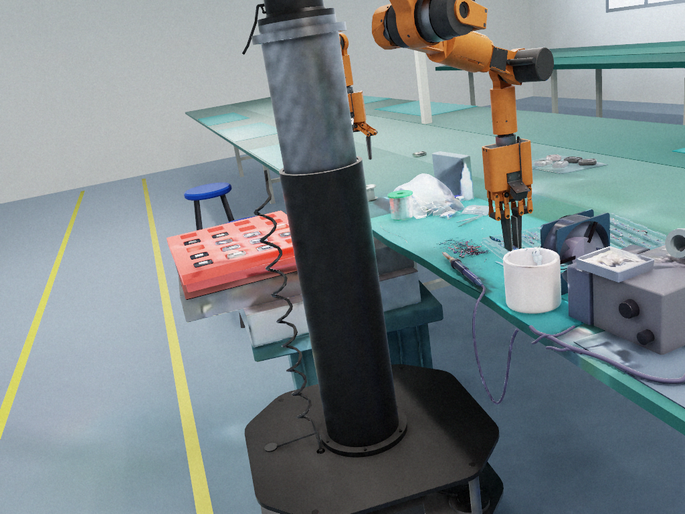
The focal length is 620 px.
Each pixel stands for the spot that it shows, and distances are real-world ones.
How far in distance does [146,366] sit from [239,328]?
45.2 centimetres

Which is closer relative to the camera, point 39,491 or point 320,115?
point 320,115

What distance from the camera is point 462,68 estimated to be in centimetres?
97.3

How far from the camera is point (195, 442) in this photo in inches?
82.84

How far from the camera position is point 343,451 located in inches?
49.65

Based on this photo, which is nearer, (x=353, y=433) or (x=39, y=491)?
(x=353, y=433)

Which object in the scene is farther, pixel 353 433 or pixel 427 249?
pixel 427 249

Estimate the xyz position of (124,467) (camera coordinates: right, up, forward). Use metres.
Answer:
(-0.713, -0.689, 2.030)

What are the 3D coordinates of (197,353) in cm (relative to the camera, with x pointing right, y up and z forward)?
(-64.5, -42.6, 274.9)

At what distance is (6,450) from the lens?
223.2 centimetres

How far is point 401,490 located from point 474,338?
0.32 m

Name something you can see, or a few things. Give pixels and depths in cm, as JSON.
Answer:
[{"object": "white round can", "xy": [543, 288], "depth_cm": 96.4}, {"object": "square grey tray", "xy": [629, 273], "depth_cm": 84.1}]

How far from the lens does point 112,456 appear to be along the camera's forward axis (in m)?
2.10

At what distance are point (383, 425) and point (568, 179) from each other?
903mm

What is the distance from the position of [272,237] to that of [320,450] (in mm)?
665

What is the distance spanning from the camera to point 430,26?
78.4 cm

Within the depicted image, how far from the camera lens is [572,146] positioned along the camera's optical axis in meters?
2.09

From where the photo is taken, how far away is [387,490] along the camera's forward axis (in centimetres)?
115.1
